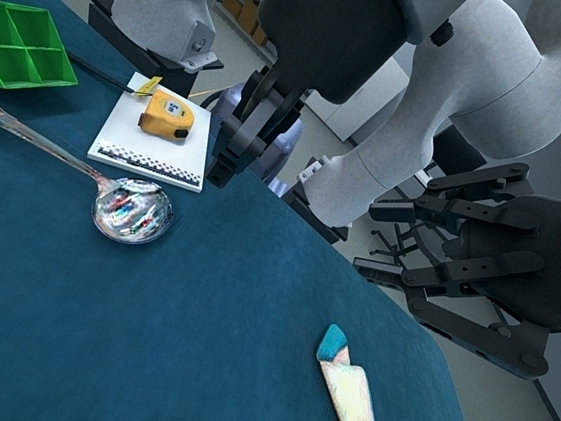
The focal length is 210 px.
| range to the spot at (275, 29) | 106 mm |
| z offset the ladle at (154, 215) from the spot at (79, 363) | 82 mm |
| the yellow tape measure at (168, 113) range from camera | 289 mm |
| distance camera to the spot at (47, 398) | 143 mm |
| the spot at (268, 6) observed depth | 107 mm |
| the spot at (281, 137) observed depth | 508 mm |
